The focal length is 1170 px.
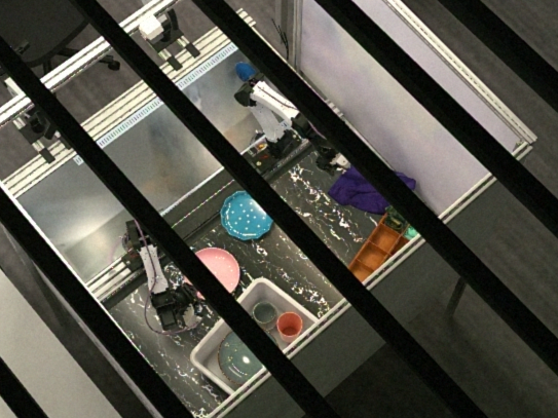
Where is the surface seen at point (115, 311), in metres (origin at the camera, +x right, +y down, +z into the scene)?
(-0.584, 0.367, 4.186)

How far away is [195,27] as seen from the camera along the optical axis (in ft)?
18.064

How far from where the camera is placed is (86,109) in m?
5.341

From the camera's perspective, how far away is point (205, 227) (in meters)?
4.322

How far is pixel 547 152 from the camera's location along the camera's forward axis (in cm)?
526.7

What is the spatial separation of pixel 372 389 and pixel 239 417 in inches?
63.35

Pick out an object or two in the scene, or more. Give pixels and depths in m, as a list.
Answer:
- pink cup (292, 331): 4.153 m

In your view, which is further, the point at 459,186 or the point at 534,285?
the point at 534,285

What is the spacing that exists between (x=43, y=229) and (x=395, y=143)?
1.326 metres

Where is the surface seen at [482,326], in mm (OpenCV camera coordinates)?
(859, 494, 4960)

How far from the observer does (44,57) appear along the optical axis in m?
4.913

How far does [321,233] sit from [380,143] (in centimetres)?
41.9

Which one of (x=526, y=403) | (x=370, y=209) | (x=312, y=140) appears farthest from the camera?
(x=526, y=403)

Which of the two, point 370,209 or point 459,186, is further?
point 370,209

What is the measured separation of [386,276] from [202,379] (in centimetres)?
109.0

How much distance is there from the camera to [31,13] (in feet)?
16.322

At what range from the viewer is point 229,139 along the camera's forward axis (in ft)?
14.577

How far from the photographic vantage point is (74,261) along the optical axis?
4.258 metres
